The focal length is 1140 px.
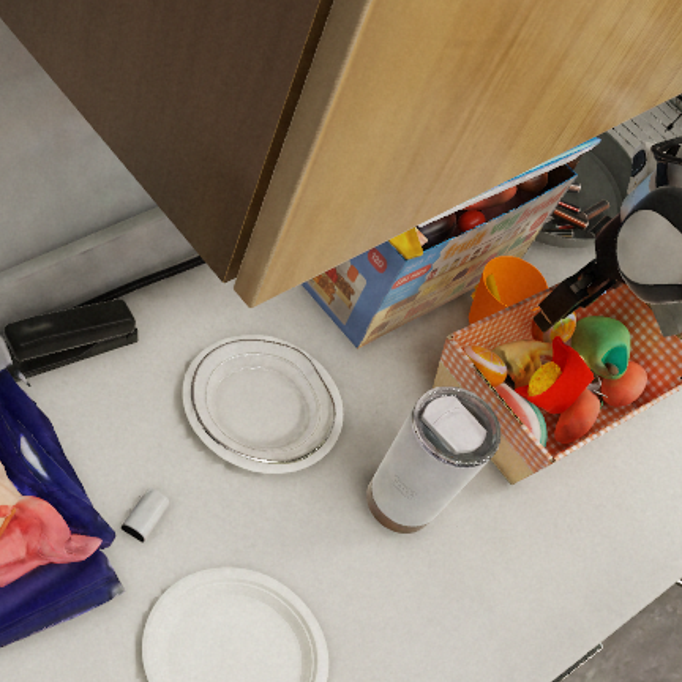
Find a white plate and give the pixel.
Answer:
(272, 670)

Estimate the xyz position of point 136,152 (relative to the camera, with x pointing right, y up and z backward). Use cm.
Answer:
(-12.6, 11.5, -70.2)

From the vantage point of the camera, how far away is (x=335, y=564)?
3.809 ft

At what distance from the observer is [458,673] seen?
1.132 metres

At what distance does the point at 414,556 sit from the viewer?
3.921 ft

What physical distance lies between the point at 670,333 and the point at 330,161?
65.4cm

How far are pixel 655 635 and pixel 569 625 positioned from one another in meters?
1.168

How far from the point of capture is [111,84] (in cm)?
69.2

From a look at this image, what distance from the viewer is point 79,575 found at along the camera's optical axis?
104.7cm

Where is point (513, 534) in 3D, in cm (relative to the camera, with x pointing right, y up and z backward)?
(18.5, -21.0, -124.9)

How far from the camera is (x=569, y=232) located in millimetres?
1526

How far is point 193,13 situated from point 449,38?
0.132m

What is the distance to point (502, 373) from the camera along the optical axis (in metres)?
1.266

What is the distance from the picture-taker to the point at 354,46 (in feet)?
1.742
